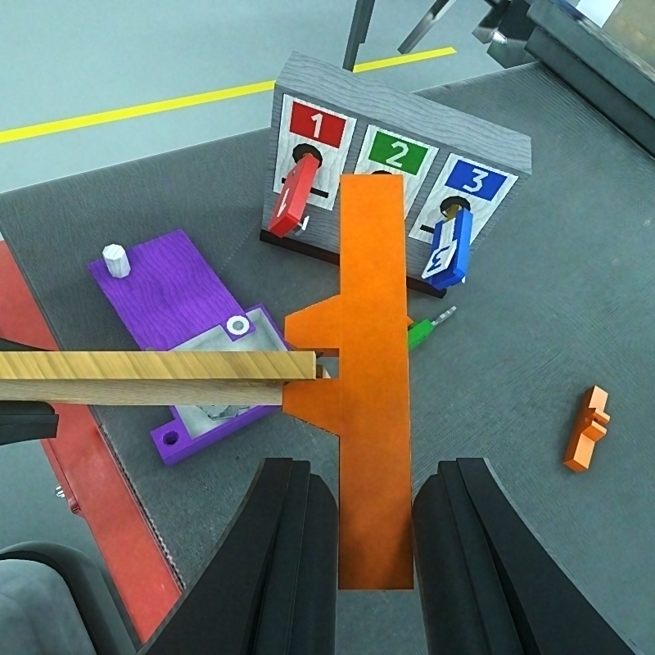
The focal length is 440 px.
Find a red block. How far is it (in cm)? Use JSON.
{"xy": [309, 165], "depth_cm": 36.1}
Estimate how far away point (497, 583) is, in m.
0.071
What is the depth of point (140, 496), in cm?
33.8
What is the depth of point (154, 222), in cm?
46.3
